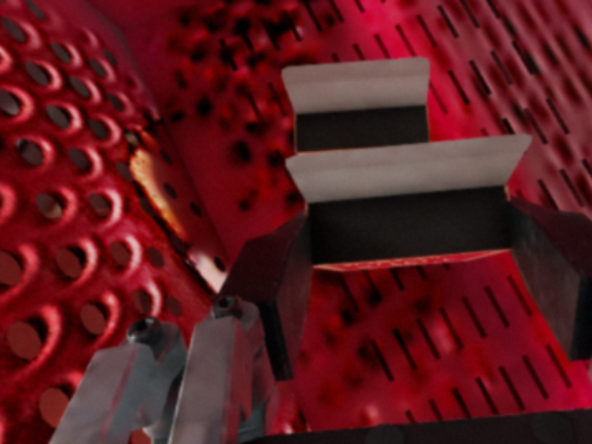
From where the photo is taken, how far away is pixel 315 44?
274 mm

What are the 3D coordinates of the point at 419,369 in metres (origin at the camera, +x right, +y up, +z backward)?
(0.071, -0.083, -0.233)

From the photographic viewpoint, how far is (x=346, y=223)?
12.3 centimetres

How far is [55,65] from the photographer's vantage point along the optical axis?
0.222 m

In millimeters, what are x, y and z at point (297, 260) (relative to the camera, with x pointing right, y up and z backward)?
(1, -9, -104)

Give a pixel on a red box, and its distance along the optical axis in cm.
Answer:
[448,217], 11.7 cm

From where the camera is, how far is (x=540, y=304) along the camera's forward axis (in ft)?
0.305

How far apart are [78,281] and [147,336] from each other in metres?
0.109

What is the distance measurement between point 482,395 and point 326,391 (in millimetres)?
87

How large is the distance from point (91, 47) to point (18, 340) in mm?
158

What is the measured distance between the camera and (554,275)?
0.273ft

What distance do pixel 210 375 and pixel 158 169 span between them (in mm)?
211

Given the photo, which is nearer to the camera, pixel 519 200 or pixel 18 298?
pixel 519 200

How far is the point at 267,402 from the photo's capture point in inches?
3.21

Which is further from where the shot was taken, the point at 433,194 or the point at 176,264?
the point at 176,264

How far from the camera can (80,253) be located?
0.176m

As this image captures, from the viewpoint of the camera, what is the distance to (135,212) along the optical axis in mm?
215

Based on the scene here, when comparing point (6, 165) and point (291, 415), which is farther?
point (291, 415)
